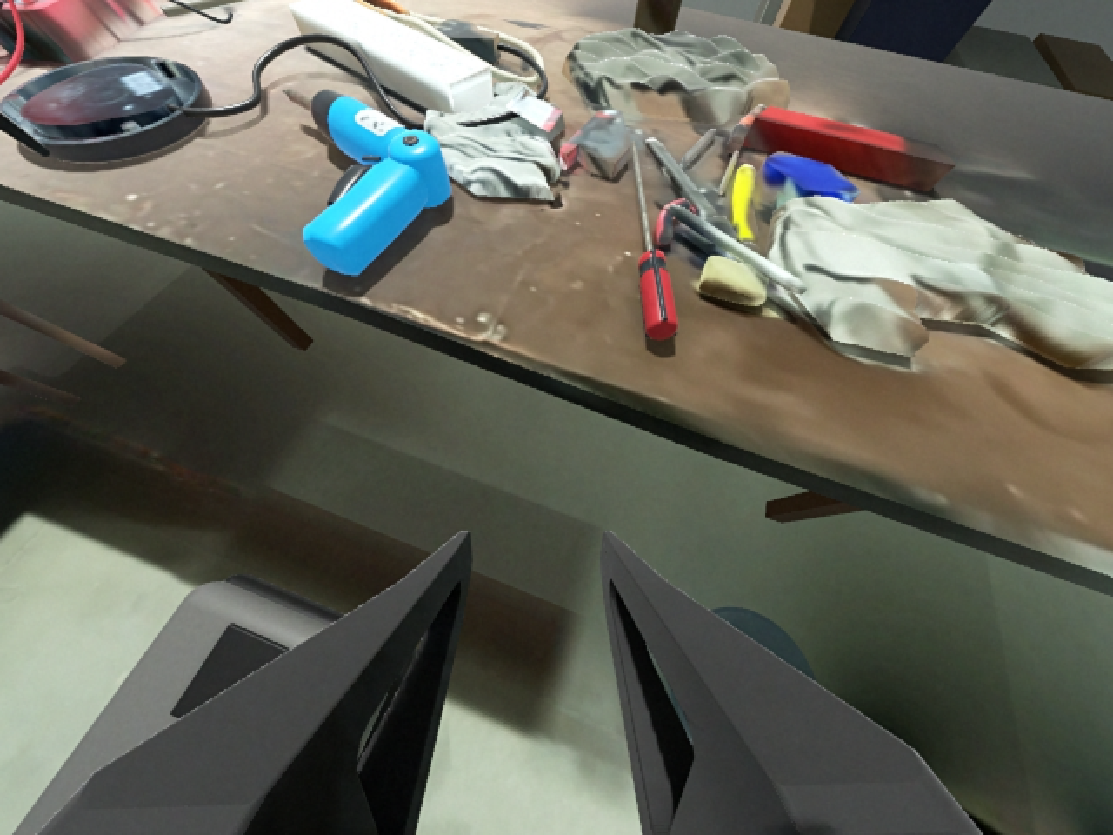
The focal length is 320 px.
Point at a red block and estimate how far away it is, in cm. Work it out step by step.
Pixel: (832, 146)
Edge pixels: (751, 123), (949, 172)
Size in pixels = √((949 − 751)² + (172 − 123)²) = 204 px
True size ≈ 19.5 cm
Distance from the camera = focal length × true size ÷ size in pixels = 320 × 19.5 ÷ 204 = 30.6 cm
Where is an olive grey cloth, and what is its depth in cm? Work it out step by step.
Pixel: (668, 72)
Edge pixels: (563, 65), (789, 86)
Size in pixels = √((789 − 563)² + (86 − 65)²) = 227 px
True size ≈ 25.0 cm
Distance from the camera = focal length × true size ÷ size in pixels = 320 × 25.0 ÷ 227 = 35.2 cm
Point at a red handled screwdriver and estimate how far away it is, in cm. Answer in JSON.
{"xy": [654, 280], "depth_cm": 23.2}
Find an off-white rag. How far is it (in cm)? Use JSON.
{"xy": [934, 265], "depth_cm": 24.7}
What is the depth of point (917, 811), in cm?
3.1
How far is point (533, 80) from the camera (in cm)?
36.6
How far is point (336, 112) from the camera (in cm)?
26.6
